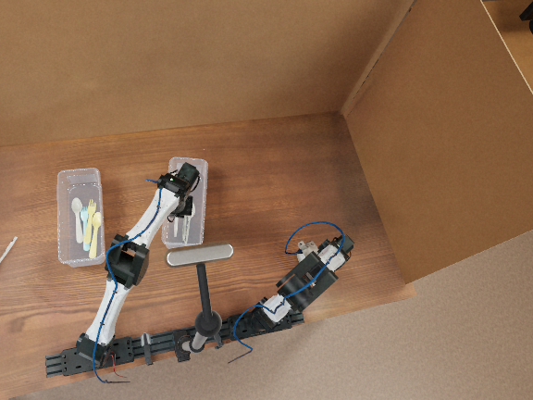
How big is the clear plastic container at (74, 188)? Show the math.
Physical span: about 32.4 cm
Opposite edges: (78, 168), (82, 266)
Apparent span = sqrt((82 - 78)^2 + (266 - 168)^2) = 98 px
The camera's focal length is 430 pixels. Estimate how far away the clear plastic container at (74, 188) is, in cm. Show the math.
Depth = focal length * physical span / apparent span = 430 * 32.4 / 98 = 142.2 cm
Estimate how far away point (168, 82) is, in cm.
140.1
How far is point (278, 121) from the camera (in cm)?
173.6
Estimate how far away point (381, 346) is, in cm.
219.1
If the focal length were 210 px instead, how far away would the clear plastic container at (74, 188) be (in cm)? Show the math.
Depth = focal length * physical span / apparent span = 210 * 32.4 / 98 = 69.4 cm
